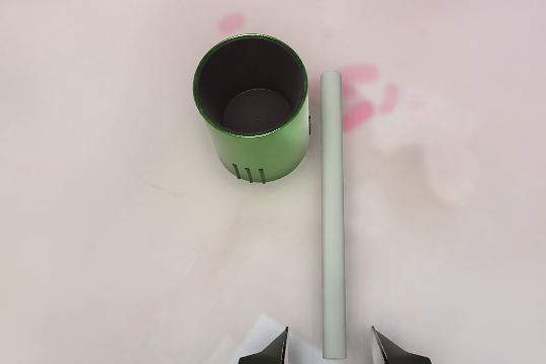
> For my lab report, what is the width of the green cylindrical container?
34 millimetres
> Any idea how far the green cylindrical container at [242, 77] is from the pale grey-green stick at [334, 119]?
37 millimetres
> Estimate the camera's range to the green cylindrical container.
216 millimetres
